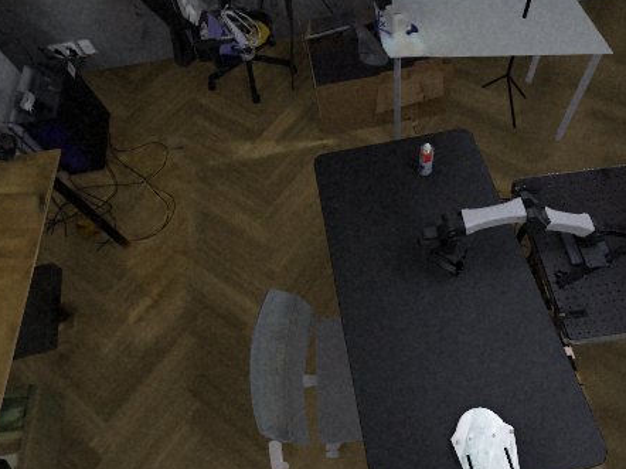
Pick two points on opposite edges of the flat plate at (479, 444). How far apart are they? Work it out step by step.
Physical span ≈ 17.4 cm
Edges: (456, 452), (515, 443)
Span in the image = √((515 - 456)² + (452 - 443)²) = 60 px
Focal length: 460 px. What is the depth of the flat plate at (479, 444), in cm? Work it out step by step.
Distance from the camera = focal length · physical span / span in the image = 460 · 17.4 / 60 = 133.4 cm
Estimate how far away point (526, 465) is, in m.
1.32
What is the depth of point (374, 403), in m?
1.42
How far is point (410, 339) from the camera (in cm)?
152.4
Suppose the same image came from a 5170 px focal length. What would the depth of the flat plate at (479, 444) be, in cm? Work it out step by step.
Distance from the camera = focal length · physical span / span in the image = 5170 · 17.4 / 60 = 1499.3 cm
